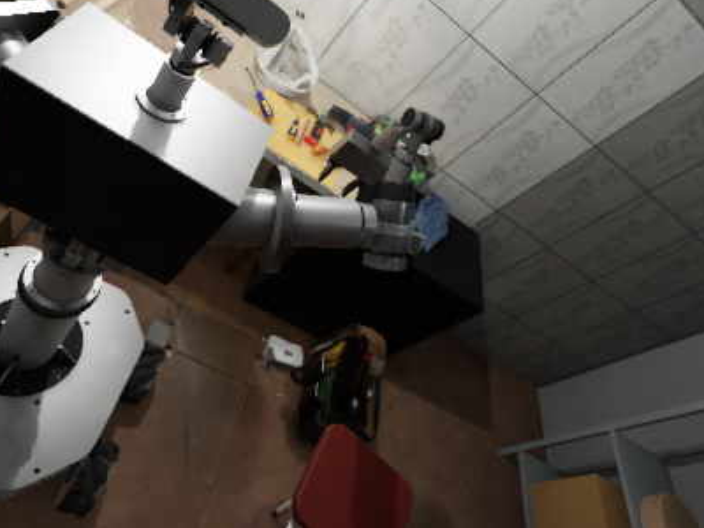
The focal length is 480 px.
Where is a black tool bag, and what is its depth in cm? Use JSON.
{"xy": [354, 386], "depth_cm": 176.0}
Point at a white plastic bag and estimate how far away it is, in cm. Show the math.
Location: (287, 85)
Endpoints: (267, 86), (308, 38)
Apparent span = sqrt((308 - 267)**2 + (86 - 38)**2) = 63 px
True span ~ 19.7 cm
Distance = focal length * true span / apparent span = 480 * 19.7 / 63 = 150.1 cm
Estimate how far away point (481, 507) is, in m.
2.181
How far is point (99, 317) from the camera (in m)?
1.326
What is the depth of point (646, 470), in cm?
202.4
